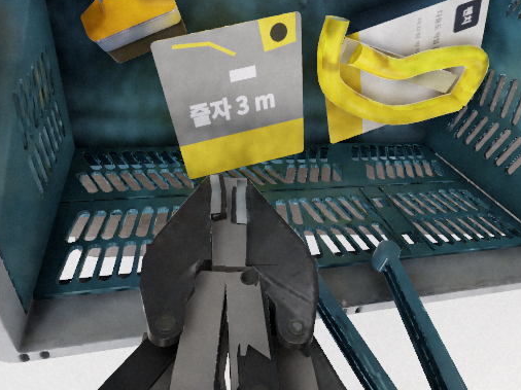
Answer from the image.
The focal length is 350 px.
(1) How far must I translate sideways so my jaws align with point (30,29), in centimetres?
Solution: Just about 9.0 centimetres to the left.
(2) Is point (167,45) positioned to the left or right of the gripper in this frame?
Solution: Left!
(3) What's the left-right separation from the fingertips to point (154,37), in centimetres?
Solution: Roughly 4.3 centimetres to the left for point (154,37).
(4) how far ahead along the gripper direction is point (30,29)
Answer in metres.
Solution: 0.076 metres or so.
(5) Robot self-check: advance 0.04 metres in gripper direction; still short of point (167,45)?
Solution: Yep
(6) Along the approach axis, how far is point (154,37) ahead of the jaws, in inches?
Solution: Point (154,37): 4.4 inches.
